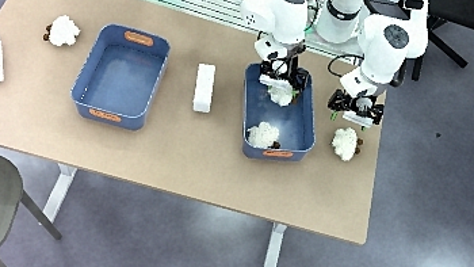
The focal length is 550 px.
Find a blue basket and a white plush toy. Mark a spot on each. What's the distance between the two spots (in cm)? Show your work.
Blue basket: at (126, 76), depth: about 159.7 cm
White plush toy: at (64, 29), depth: about 159.5 cm
Offset across the image: about 22.6 cm
Depth offset = 159.7 - 159.5 = 0.2 cm
Distance = sqrt(offset across the image^2 + depth offset^2) = sqrt(22.6^2 + 0.2^2) = 22.6 cm
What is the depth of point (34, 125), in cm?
147.8
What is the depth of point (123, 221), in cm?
228.2
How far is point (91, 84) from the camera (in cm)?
156.1
